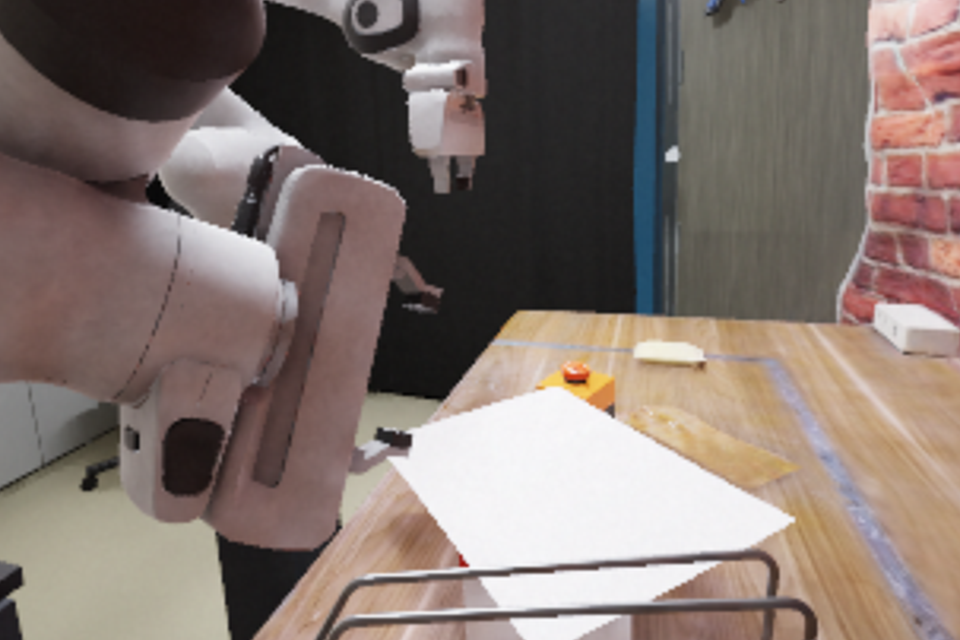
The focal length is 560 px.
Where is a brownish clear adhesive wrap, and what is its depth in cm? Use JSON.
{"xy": [695, 441], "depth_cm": 66.3}
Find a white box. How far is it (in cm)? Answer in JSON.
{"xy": [926, 334], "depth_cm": 87.6}
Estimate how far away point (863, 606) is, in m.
0.423
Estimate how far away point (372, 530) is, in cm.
53.5
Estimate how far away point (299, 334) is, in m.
0.292
